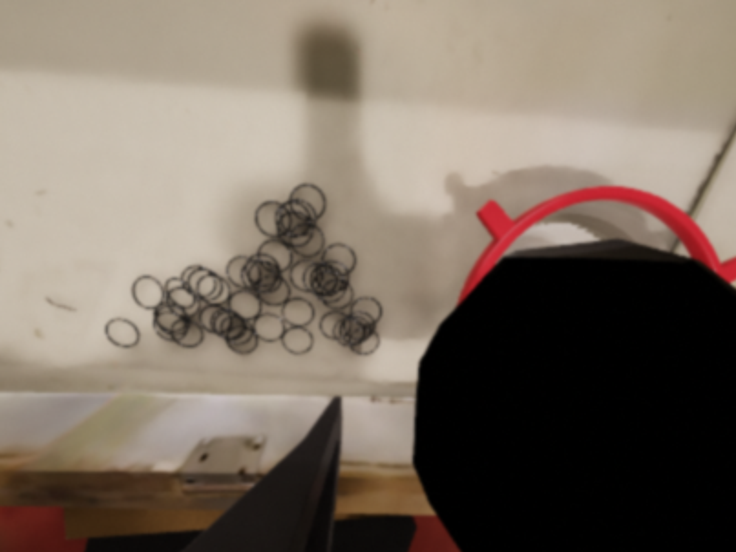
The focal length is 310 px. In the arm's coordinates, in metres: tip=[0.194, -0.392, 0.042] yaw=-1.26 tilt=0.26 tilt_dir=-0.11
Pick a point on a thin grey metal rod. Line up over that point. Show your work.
Thin grey metal rod: at (720, 161)
Spot straight below the gripper: (374, 350)
Gap right in the image ≈ 0.174 m
Gap up in the image ≈ 0.108 m
Image right, in the arm's axes = (cos(yaw), sin(yaw)) = (cos(-1.26), sin(-1.26)) = (0.306, -0.952)
Image up, in the arm's axes = (-sin(yaw), cos(yaw)) = (0.952, 0.306)
Move = gap right × image right + gap up × image up = 0.174 × (0.306, -0.952) + 0.108 × (0.952, 0.306) = (0.156, -0.133) m
New position = tip + move = (0.194, -0.392) + (0.156, -0.133) = (0.350, -0.525) m
Length of the move = √(0.156² + (-0.133)²) = 0.205 m
Lined up before the move (within 0.02 m)? 0.205 ≥ 0.02, so no
